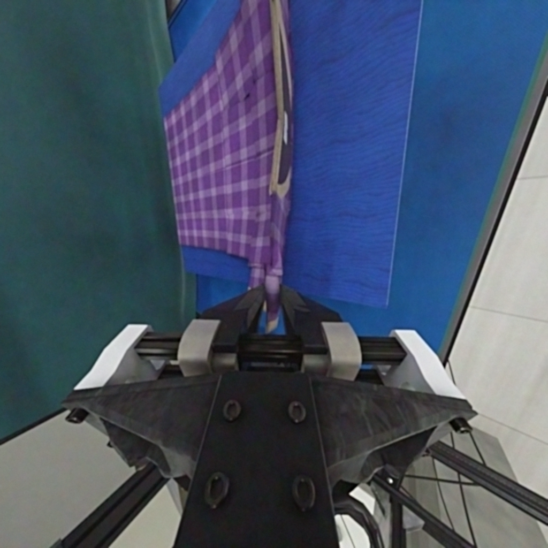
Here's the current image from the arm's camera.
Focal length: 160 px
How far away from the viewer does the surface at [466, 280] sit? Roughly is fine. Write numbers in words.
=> twenty-one centimetres
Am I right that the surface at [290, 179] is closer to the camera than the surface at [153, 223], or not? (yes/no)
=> yes
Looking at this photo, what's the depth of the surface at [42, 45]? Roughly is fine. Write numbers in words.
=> thirty-three centimetres
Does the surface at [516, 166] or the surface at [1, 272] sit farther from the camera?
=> the surface at [1, 272]
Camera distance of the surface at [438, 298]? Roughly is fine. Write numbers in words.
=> twenty-three centimetres
